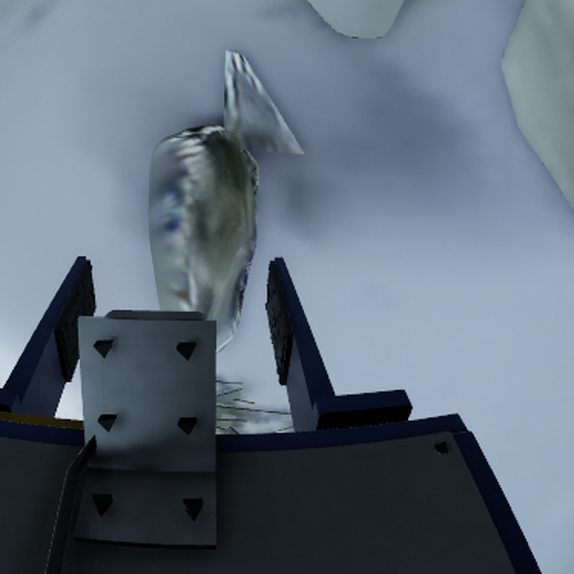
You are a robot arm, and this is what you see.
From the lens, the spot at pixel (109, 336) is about three inches away.
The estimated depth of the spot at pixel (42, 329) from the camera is six inches.
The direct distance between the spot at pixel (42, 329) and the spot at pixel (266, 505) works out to four inches.
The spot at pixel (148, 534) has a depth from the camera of three inches.
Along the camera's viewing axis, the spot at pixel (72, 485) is three inches out.
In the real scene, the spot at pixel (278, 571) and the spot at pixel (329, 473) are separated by one inch, point to point.
